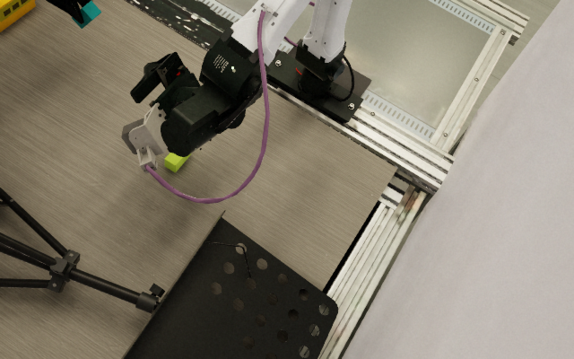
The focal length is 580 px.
Comparing the teal block at (89, 12) and the spot at pixel (183, 50), the smaller distance from the camera belongs to the teal block at (89, 12).
The depth of the black stand at (217, 330) is 0.874 m.
Measured from the camera, the spot at pixel (28, 147) is 1.029 m away.
Between the spot at pixel (514, 199) and the spot at pixel (337, 195), the object deeper in the scene is the spot at pixel (337, 195).
Measured from the camera, the spot at pixel (565, 283) is 0.297 m away.
Of the spot at pixel (5, 293) and the spot at pixel (480, 337), the more distant from the viewpoint is the spot at pixel (5, 293).
From the black stand at (217, 330) to the teal block at (89, 12) it is 0.592 m.
